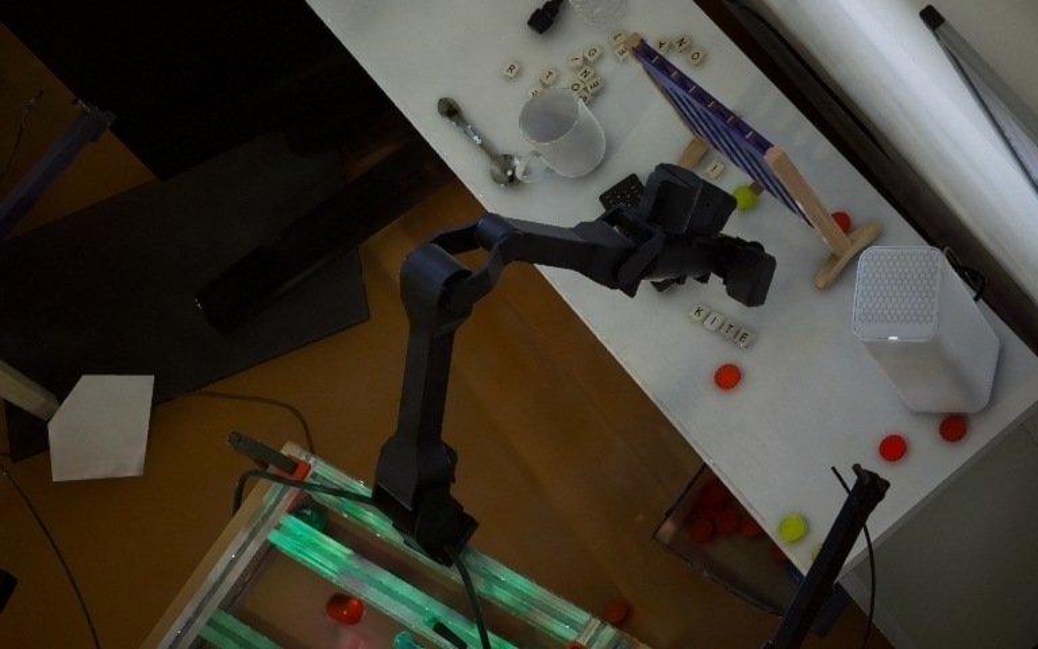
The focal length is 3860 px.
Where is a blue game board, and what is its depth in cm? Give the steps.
Pixel: (679, 89)
Endpoints: (655, 88), (851, 258)
Size in pixels = √((851 − 655)² + (258 − 88)²) = 259 px
True size ≈ 30.9 cm
Depth = focal length × true size ÷ size in pixels = 3860 × 30.9 ÷ 259 = 460.5 cm
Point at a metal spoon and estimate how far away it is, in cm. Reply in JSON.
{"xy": [506, 165], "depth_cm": 477.5}
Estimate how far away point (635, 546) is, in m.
5.184
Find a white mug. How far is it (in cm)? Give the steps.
Pixel: (556, 107)
Endpoints: (560, 86), (560, 174)
Size in pixels = 174 − 86 = 88 px
True size ≈ 10.8 cm
Depth = focal length × true size ÷ size in pixels = 3860 × 10.8 ÷ 88 = 473.7 cm
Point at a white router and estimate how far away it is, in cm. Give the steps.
Pixel: (945, 338)
Endpoints: (875, 363), (971, 297)
Size in pixels = √((971 − 875)² + (363 − 297)²) = 116 px
True size ≈ 12.8 cm
Depth = focal length × true size ÷ size in pixels = 3860 × 12.8 ÷ 116 = 425.9 cm
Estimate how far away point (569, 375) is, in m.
5.359
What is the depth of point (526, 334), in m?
5.421
